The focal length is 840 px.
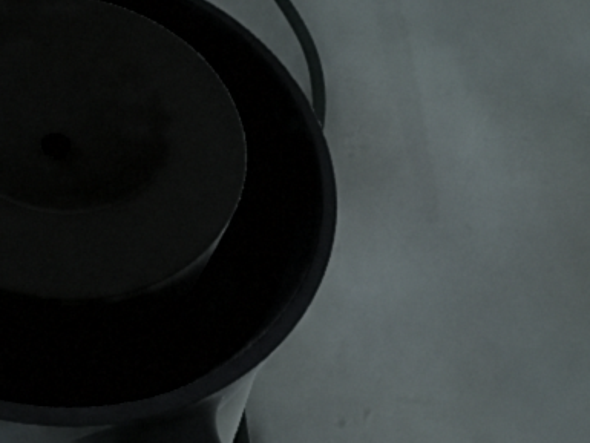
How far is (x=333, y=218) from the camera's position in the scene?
202 millimetres

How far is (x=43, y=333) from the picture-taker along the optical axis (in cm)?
17.5

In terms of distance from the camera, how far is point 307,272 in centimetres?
19.3

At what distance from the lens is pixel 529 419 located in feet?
1.32

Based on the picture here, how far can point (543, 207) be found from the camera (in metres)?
0.47

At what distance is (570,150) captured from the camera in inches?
19.69

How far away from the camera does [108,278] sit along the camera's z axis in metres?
0.17

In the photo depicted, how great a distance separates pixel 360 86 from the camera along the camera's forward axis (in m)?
0.48
